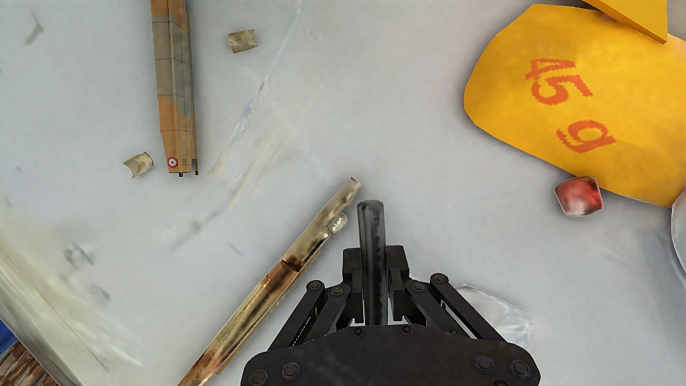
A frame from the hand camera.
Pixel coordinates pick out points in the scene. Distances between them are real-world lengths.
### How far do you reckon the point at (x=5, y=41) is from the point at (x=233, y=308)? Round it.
Roughly 8 in.

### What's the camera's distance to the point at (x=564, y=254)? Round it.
Roughly 8 in.

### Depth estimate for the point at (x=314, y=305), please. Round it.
Roughly 6 in.

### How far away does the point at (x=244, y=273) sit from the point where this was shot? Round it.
Roughly 9 in.

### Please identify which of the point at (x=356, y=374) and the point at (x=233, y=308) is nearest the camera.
The point at (x=356, y=374).

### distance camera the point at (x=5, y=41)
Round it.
Roughly 9 in.

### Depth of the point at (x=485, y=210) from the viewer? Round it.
Roughly 8 in.

